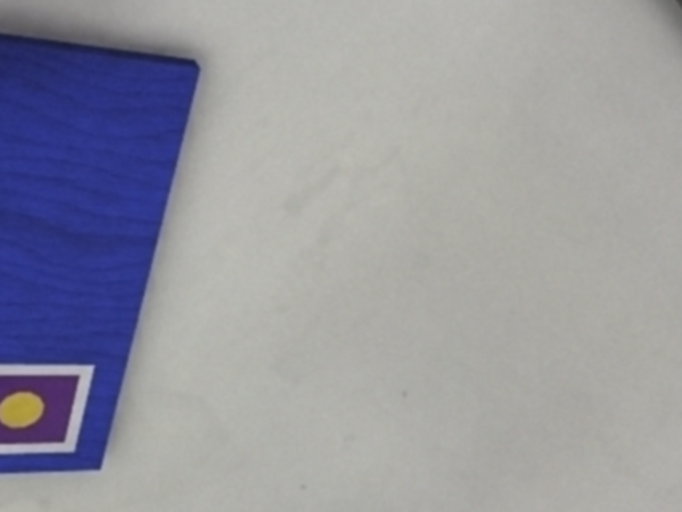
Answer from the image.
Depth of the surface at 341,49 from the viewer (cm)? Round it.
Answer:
27 centimetres
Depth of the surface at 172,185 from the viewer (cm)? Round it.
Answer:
28 centimetres
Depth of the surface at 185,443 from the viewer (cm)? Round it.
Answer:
32 centimetres
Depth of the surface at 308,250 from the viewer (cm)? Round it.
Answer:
30 centimetres
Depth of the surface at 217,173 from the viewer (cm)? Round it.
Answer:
28 centimetres
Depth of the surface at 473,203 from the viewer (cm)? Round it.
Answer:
31 centimetres
